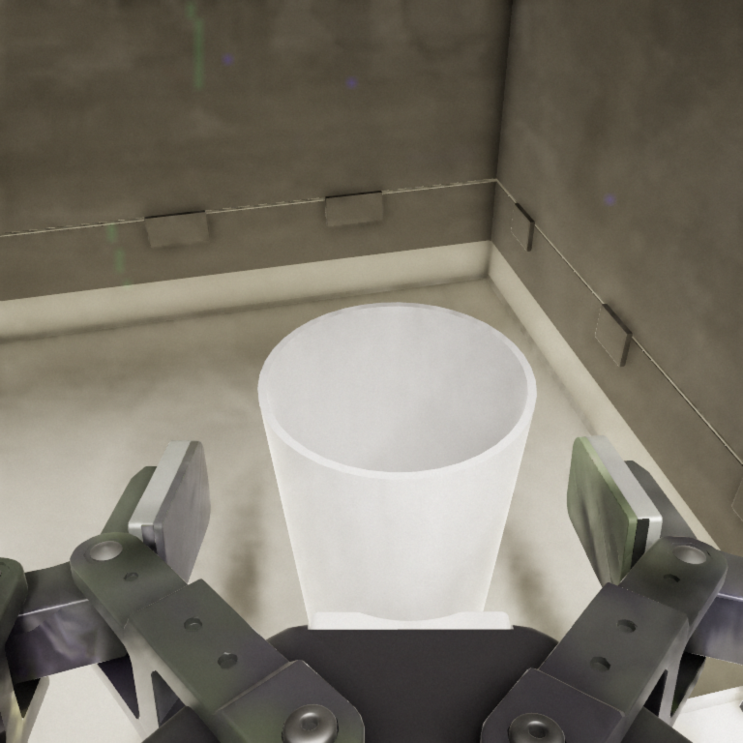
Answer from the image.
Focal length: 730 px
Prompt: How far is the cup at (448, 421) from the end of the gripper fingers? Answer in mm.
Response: 37 millimetres

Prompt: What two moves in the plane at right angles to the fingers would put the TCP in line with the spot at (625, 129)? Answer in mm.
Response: right 87 millimetres / up 65 millimetres

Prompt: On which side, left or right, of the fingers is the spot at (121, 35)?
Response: left

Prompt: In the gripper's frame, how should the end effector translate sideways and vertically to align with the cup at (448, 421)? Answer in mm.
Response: right 18 millimetres / down 10 millimetres

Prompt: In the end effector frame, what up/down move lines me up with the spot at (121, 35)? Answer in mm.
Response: up 97 millimetres

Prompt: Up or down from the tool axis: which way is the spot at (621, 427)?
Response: down

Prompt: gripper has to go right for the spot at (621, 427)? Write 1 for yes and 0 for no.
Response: 1

